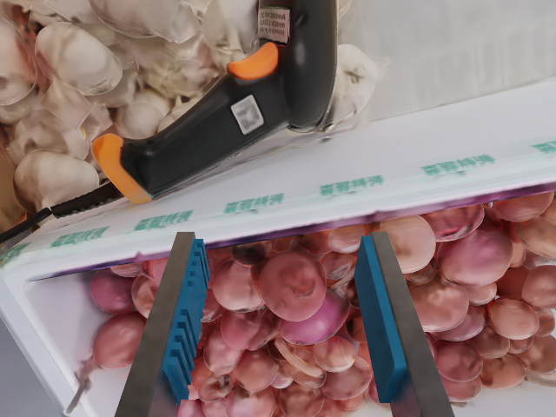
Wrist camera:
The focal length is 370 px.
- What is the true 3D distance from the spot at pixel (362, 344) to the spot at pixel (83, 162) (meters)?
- Around 0.297 meters
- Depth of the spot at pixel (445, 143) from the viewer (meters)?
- Around 0.208 meters
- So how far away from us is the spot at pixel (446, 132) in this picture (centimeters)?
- Around 22.7 centimeters
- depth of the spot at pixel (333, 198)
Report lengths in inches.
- Around 7.2 inches
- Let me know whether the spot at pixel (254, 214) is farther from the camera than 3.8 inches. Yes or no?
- Yes
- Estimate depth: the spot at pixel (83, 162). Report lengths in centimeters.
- Around 26.5 centimeters
